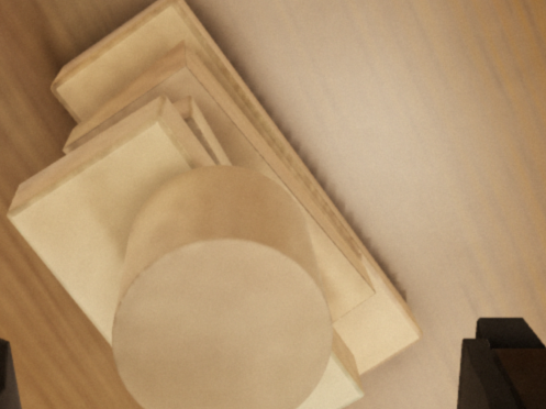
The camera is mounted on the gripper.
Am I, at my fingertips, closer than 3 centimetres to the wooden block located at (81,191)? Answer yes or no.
no
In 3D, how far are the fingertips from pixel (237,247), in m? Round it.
approximately 0.02 metres
